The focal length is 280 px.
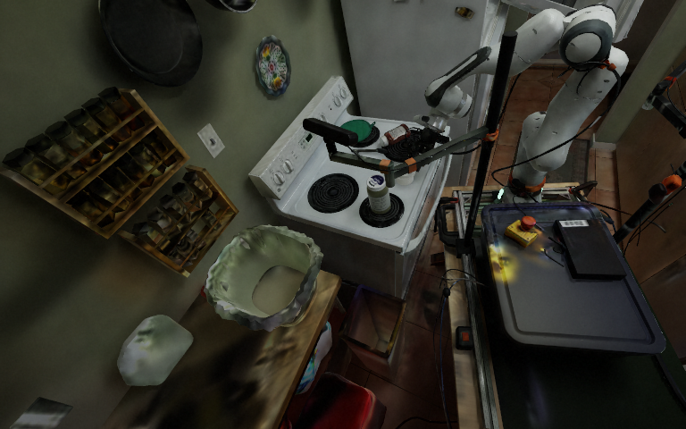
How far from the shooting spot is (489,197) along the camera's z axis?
1.311m

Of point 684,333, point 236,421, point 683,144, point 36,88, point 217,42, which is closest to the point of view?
point 36,88

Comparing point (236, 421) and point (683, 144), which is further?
point (683, 144)

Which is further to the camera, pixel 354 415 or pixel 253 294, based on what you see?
pixel 253 294

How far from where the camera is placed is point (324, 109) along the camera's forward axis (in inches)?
54.90

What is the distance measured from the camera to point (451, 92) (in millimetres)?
1008

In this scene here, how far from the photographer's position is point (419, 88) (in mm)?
1587

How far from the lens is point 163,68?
0.817 m

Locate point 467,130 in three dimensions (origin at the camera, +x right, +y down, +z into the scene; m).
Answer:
(0.741, -0.502, 1.680)

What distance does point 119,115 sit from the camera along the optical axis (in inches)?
28.00

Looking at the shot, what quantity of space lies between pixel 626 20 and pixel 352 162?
1388mm

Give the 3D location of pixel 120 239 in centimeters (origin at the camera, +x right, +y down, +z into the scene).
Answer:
(-65.1, 7.2, 82.6)

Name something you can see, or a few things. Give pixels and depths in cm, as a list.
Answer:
- large container (241,277): 101.5 cm
- brown open container (379,345): 169.1 cm

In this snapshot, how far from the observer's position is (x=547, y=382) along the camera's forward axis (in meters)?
0.878

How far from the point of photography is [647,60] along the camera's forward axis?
1.737 meters

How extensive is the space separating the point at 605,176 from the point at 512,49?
2.189 meters

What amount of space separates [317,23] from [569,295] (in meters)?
1.534

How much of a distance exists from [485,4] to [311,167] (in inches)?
40.26
